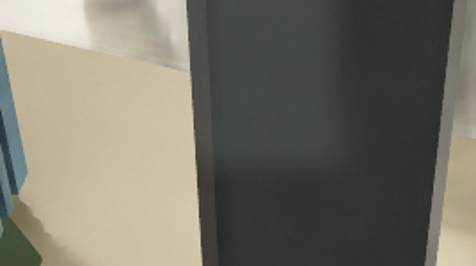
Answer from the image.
Q1. Question for the scene: gripper goes 0.8 inches ahead in its facing direction — is pixel (x=66, y=15) still beyond it?
A1. Yes

Q2. Say whether the arm needs to shift left or right to align with pixel (x=430, y=91).
A2. Right

Q3. For this frame, decide whether the end effector is aligned with pixel (x=398, y=38) to within 1.5 inches.
A3. Yes

Q4. Is pixel (x=66, y=15) on the left or right of the gripper as seen in the photo?
A4. Left

